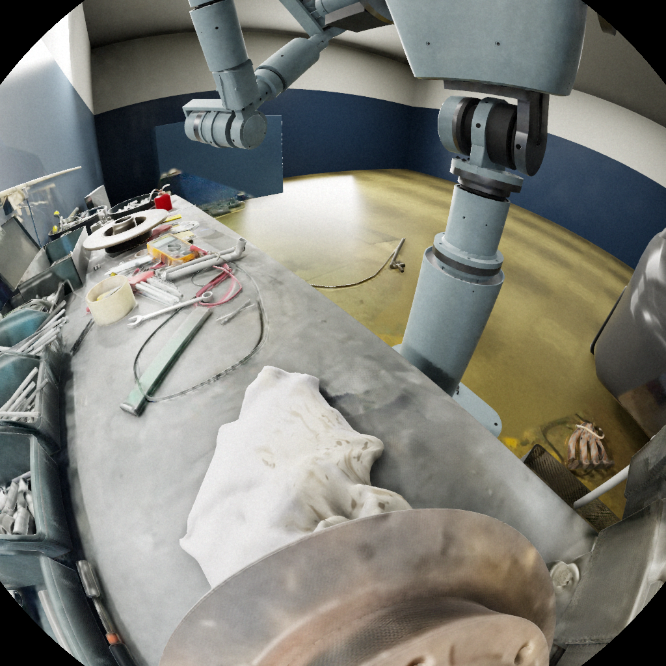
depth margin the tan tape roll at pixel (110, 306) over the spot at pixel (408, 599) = 11 inches
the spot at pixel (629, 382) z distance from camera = 32 inches
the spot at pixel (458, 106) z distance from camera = 12 inches
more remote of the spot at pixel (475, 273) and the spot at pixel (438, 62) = the spot at pixel (475, 273)
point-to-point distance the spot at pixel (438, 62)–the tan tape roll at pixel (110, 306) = 24 inches
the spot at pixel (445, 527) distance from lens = 5 inches
